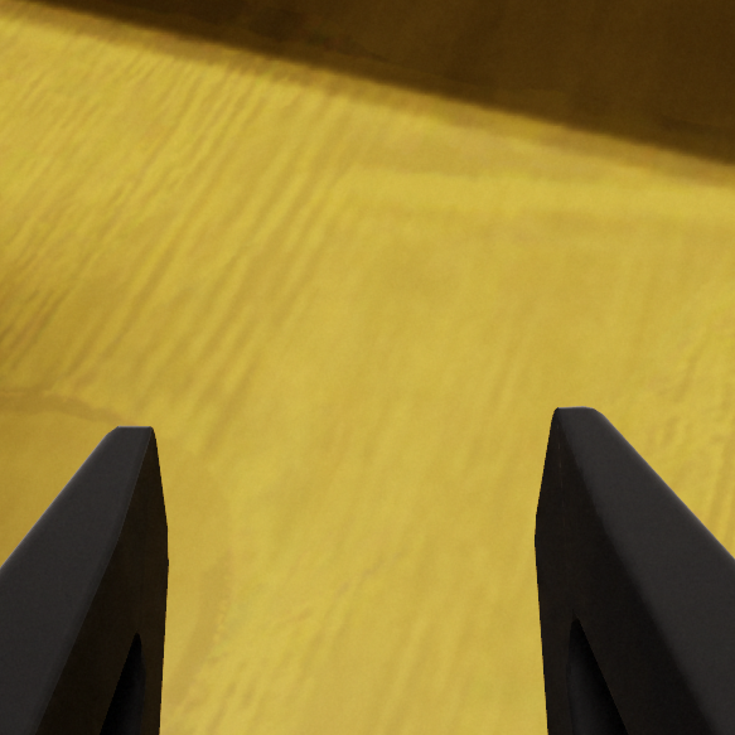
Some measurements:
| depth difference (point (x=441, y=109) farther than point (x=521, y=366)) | 62 mm. |
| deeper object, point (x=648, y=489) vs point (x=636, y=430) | Point (x=636, y=430). |
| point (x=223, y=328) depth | 319 mm. |
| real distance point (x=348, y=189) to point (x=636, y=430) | 104 mm. |
